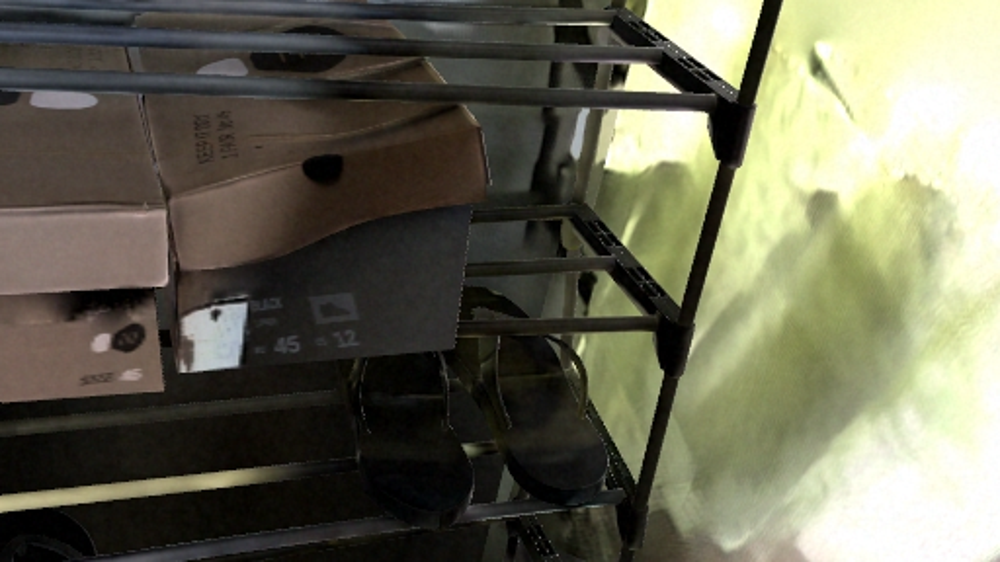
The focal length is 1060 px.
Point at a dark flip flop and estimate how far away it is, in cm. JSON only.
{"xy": [543, 418], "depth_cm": 90.3}
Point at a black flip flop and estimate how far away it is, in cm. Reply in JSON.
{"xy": [397, 391], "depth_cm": 90.2}
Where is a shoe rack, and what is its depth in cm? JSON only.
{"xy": [647, 297], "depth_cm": 79.5}
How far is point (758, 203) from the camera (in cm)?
108.2
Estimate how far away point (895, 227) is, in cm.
116.5
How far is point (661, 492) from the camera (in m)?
1.189
